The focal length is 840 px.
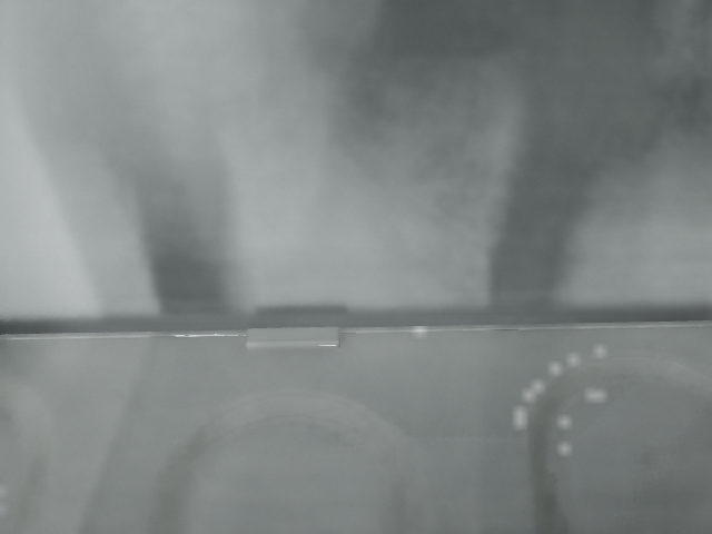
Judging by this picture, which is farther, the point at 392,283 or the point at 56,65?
the point at 392,283

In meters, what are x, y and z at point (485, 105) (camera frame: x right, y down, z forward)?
(0.029, -0.037, 0.190)

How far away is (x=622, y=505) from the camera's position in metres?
0.18

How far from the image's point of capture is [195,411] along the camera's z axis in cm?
19.9

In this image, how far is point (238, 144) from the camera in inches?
7.66

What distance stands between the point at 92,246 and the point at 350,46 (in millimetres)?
82

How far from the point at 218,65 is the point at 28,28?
0.132 ft

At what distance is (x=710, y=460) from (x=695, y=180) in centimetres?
6.6

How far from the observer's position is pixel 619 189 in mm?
203

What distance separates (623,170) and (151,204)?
11.3 centimetres

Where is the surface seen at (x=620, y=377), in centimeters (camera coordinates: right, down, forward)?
(6.5, 2.7, 20.8)

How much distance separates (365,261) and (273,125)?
44mm

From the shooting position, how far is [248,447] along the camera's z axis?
0.637 feet

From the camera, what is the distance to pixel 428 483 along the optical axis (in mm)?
184

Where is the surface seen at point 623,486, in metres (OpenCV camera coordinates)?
(0.059, 0.049, 0.186)

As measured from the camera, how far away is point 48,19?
0.581 feet

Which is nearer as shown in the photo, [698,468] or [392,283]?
[698,468]

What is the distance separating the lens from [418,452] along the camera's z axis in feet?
0.62

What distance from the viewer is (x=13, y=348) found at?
0.698ft

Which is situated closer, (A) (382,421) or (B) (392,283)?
(A) (382,421)

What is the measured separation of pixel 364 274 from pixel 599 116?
0.226 ft
